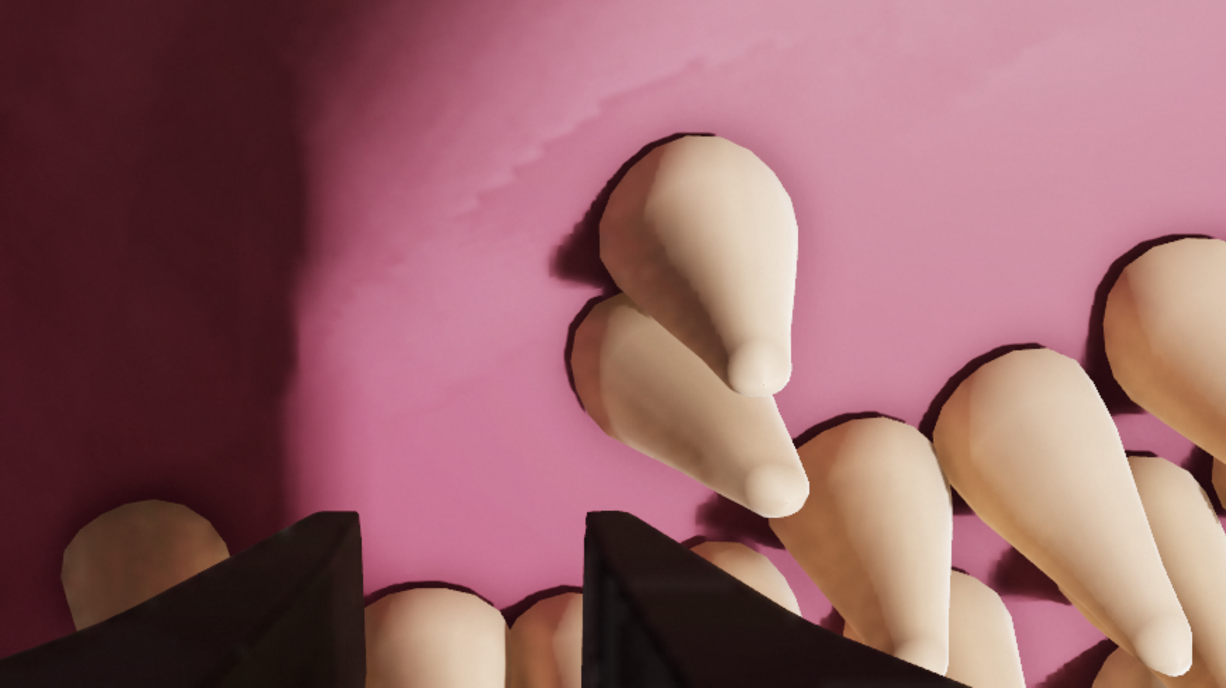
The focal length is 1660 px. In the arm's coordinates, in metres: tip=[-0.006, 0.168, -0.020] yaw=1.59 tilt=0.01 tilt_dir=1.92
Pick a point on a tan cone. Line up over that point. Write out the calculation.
Tan cone: pixel (1083, 498)
Going straight down, the gripper lands at: (478, 234)
Offset right in the picture ≈ 0.057 m
Offset up in the picture ≈ -0.017 m
Picture right, in the arm's axes = (cos(yaw), sin(yaw)) = (cos(1.59), sin(1.59)) = (-0.019, 1.000)
Picture up, in the arm's axes = (-sin(yaw), cos(yaw)) = (-1.000, -0.019)
Move = offset right · picture right + offset up · picture up = 0.057 · (-0.019, 1.000) + (-0.017) · (-1.000, -0.019) = (0.016, 0.057) m
New position = tip + move = (-0.006, 0.168) + (0.016, 0.057) = (0.010, 0.225) m
Distance to move = √(0.016² + 0.057²) = 0.059 m
Lined up before moving (within 0.02 m)? 0.059 ≥ 0.02, so no
